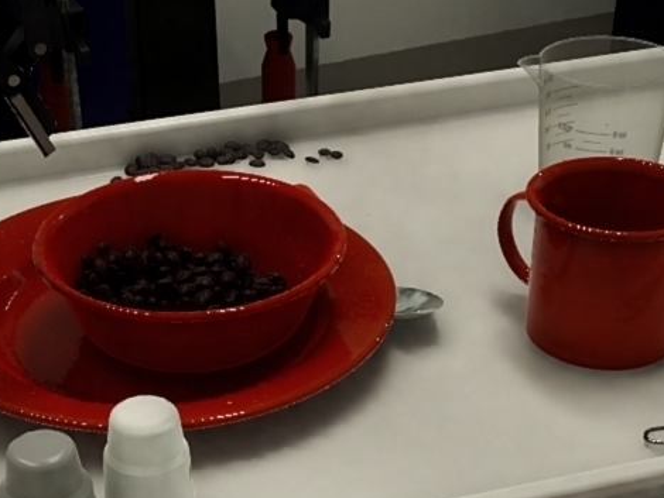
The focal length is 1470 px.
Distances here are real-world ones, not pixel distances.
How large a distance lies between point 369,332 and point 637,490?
0.519ft

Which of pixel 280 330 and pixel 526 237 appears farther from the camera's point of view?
pixel 526 237

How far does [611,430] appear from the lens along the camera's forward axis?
28.21 inches

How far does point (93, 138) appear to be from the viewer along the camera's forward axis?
0.96 metres

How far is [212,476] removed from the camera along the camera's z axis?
2.227ft

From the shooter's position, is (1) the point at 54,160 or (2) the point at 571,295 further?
(1) the point at 54,160

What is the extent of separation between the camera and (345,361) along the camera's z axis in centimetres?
72.2

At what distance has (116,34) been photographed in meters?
2.37

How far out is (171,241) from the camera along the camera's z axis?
839 millimetres

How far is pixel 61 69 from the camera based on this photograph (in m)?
1.20

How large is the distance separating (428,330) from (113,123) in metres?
1.73

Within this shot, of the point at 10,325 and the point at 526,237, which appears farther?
the point at 526,237

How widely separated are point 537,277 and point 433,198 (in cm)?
18.2

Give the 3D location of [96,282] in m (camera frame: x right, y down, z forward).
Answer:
(-0.127, 0.018, 0.788)

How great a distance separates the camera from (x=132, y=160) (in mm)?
972

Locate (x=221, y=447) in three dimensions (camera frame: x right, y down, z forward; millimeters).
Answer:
(-53, 95, 699)

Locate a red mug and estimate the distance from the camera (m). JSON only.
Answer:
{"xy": [618, 241], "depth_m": 0.726}

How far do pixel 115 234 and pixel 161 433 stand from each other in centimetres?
25.1
